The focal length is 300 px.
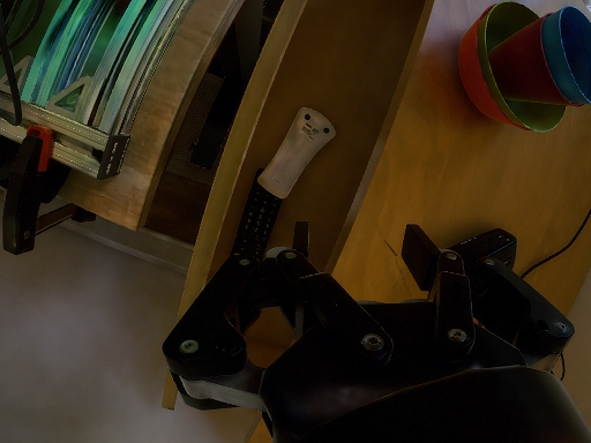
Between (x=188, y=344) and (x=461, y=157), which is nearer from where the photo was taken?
(x=188, y=344)

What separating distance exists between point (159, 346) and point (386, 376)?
596mm

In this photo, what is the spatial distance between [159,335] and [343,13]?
27.76 inches

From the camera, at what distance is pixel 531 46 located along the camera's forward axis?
0.140 meters

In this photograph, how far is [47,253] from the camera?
0.609 m

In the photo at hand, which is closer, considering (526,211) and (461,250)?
(461,250)

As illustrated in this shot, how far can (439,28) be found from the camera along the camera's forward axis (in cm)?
21.2

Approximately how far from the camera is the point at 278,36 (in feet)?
0.791

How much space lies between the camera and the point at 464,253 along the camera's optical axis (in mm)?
250

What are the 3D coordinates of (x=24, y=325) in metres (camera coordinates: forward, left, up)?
(0.377, 0.516, -0.199)

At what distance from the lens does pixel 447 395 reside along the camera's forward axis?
36 millimetres

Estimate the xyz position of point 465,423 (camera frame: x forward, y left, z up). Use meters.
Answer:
(0.030, -0.024, -0.028)

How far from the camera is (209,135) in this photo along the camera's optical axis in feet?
2.640

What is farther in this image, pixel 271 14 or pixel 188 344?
pixel 271 14

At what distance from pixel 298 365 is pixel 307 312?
29mm

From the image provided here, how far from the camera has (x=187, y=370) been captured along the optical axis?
70 mm

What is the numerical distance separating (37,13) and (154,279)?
2.404 ft

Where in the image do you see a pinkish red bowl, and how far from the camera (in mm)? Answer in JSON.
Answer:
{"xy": [484, 103], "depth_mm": 206}
